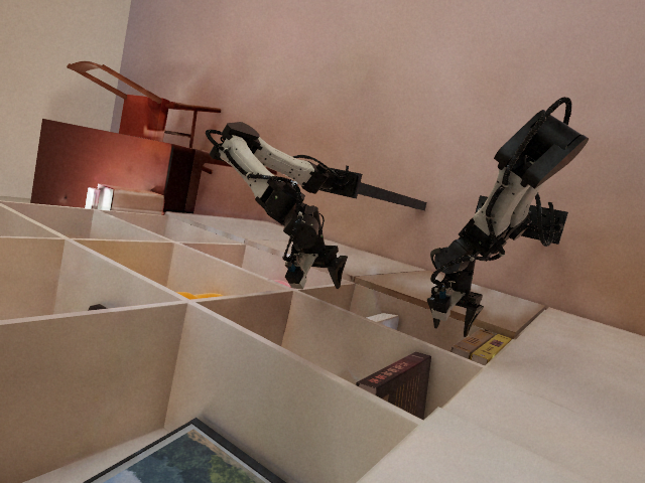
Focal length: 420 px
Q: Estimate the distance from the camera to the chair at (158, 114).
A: That's 2.52m.
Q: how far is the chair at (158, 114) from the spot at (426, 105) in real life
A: They're about 1.57m apart.
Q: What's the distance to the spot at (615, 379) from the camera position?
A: Estimated at 0.92m.
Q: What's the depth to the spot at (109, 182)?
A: Estimated at 2.24m.
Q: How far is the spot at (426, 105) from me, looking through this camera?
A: Maybe 2.07m.
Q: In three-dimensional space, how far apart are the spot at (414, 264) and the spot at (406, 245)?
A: Looks like 0.10m.
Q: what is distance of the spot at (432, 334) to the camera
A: Somewhere near 1.26m.
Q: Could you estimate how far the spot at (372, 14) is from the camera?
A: I'd say 2.25m.
